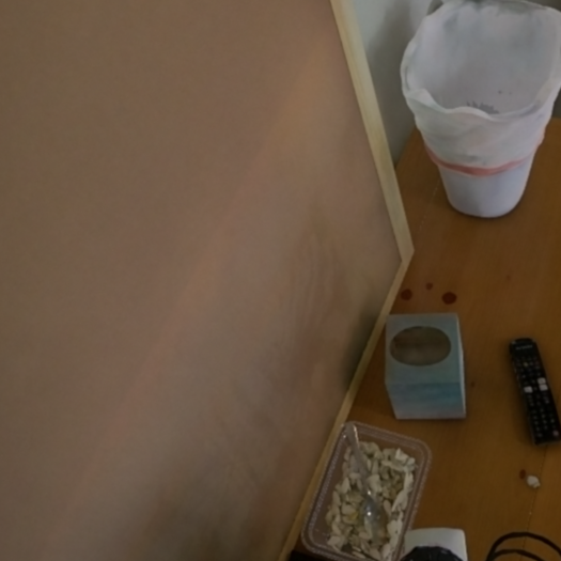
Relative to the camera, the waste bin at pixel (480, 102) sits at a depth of 1.396 meters.
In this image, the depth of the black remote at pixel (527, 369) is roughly 1.183 meters.
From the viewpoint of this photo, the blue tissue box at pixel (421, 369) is 1.111 meters away.
